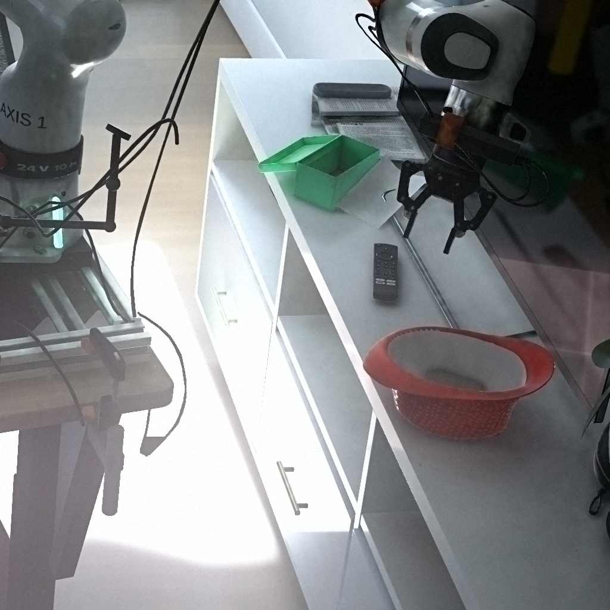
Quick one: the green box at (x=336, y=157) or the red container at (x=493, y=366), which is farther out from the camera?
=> the green box
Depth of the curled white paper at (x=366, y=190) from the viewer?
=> 3.21 m
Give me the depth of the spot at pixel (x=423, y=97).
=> 2.65 m
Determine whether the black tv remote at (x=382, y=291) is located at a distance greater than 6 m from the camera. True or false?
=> false
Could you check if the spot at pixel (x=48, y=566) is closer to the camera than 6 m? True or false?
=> true
